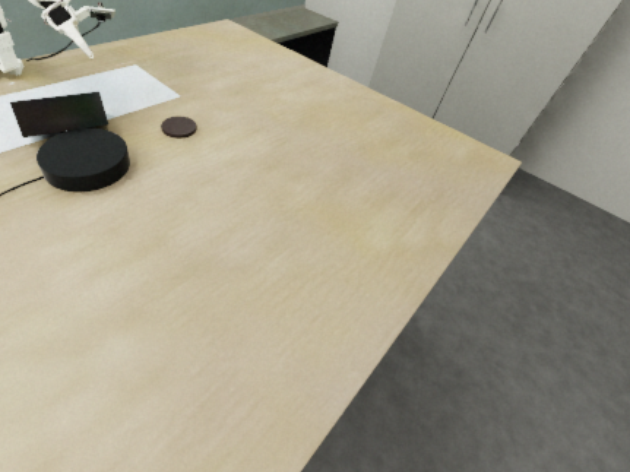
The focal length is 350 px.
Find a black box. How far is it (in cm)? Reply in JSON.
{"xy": [46, 114], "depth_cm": 65.2}
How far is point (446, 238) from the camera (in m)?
0.661
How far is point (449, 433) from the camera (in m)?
1.121
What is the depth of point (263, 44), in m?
1.209
